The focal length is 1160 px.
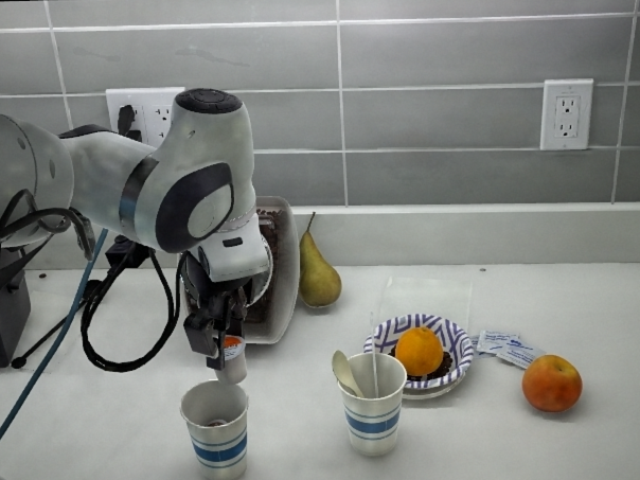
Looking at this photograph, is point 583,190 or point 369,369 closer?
point 369,369

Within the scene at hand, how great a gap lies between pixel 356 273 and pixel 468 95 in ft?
1.107

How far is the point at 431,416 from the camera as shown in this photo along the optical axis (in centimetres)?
154.5

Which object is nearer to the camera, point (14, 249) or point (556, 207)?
point (14, 249)

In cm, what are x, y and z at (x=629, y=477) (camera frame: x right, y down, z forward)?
(38.7, 29.6, 144.3)

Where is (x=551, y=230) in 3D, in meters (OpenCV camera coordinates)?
(0.353, -0.015, 1.762)

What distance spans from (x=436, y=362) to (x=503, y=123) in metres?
0.367

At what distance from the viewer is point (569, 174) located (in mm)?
1724

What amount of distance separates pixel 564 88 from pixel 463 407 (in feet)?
1.535

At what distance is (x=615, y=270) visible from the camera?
1.777m

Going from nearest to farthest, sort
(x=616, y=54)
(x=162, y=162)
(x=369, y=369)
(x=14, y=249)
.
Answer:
(x=162, y=162), (x=14, y=249), (x=369, y=369), (x=616, y=54)

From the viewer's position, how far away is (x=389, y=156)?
5.644 feet

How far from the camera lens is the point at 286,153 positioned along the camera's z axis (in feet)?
5.640

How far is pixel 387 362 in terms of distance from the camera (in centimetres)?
148.2

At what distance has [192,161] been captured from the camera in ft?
3.748

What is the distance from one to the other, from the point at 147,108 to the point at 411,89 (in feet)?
1.252

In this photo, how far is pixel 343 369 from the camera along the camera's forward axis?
1.464 metres
